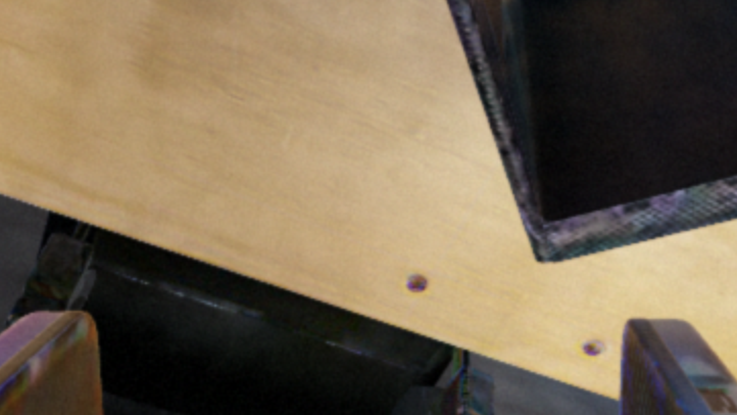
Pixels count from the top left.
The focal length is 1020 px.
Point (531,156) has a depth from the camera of 23.2 centimetres.
